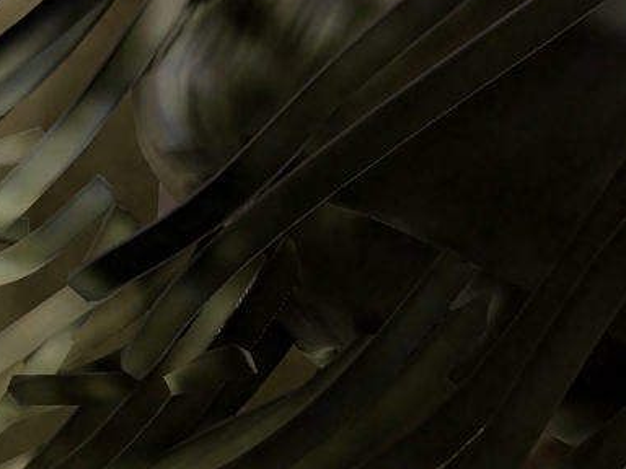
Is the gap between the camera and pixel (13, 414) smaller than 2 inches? no
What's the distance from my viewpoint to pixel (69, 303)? around 5 inches
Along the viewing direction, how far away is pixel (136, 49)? around 4 inches
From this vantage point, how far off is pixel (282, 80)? around 4 inches
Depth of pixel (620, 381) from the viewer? around 4 inches
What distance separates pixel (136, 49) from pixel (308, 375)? around 4 inches
